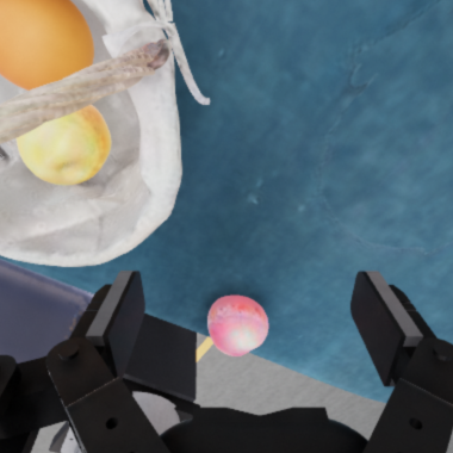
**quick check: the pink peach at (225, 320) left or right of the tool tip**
Left, as far as I can tell.

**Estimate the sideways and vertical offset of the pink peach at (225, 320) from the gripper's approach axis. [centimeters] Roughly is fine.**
It's 1 centimeter left and 18 centimeters down.

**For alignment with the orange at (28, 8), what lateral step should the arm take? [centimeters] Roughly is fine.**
Probably 13 centimeters left.

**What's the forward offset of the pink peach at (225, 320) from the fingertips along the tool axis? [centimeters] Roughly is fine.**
Close to 18 centimeters.

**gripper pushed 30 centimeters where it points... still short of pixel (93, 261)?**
no

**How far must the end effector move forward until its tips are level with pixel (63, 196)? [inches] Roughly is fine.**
Pixel (63, 196): 6 inches.

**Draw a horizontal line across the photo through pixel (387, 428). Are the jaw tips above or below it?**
In the photo, the jaw tips are above pixel (387, 428).

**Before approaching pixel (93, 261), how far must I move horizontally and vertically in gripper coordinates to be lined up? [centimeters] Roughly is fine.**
Move 12 centimeters left and 6 centimeters down.

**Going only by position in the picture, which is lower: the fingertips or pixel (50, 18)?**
The fingertips are lower in the picture.

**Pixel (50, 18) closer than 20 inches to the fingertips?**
yes

